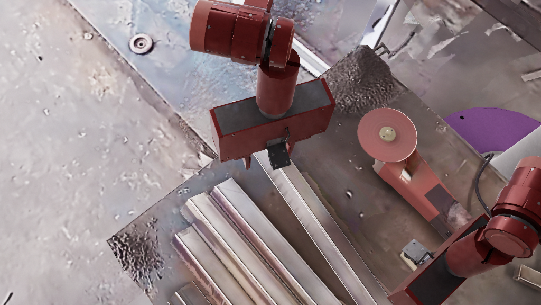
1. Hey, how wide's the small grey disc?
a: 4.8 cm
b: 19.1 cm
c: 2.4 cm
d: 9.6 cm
d
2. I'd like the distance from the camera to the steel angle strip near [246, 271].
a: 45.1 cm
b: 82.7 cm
b
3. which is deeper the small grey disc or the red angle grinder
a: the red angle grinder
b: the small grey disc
b
